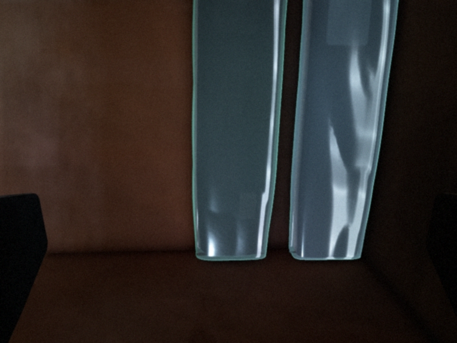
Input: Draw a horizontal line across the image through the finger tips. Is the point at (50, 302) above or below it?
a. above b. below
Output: b.
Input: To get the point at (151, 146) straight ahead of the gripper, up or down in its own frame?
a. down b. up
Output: a.
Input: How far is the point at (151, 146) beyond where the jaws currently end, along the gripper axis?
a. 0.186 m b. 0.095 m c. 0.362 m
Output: a.
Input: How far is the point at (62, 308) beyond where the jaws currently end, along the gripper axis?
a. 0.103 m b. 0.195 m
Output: a.
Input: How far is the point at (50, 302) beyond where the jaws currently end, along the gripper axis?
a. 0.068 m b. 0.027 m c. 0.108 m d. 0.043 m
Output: c.
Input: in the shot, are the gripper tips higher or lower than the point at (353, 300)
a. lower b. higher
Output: b.
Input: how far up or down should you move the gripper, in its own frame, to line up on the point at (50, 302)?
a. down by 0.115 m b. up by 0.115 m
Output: a.
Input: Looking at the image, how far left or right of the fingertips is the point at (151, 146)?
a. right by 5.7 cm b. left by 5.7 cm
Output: b.
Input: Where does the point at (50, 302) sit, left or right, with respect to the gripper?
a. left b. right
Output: a.
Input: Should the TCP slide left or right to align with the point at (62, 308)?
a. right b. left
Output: b.
